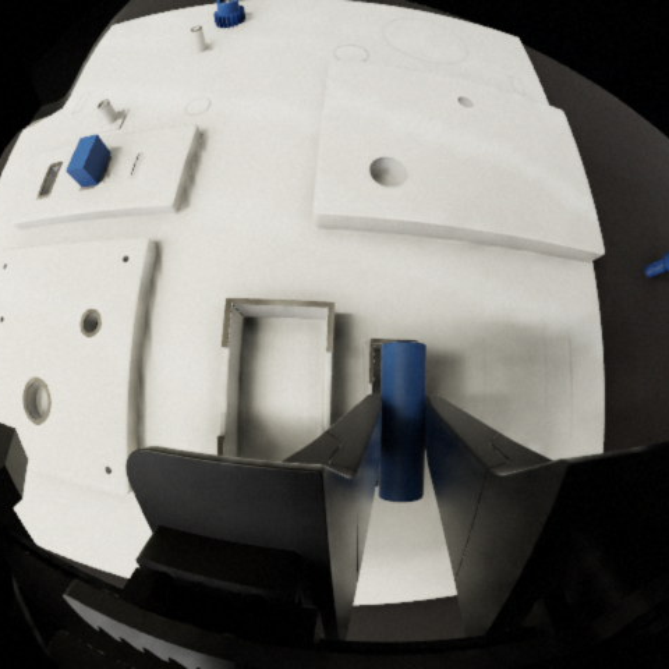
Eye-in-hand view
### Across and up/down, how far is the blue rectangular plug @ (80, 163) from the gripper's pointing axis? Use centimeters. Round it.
15 cm left, 10 cm up

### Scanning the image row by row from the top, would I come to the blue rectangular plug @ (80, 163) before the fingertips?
yes

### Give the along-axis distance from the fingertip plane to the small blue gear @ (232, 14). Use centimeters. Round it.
11 cm

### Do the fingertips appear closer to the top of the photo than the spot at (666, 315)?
no

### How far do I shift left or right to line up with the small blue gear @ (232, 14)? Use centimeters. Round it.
11 cm left

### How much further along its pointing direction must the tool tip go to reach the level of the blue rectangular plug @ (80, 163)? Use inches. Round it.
1 in

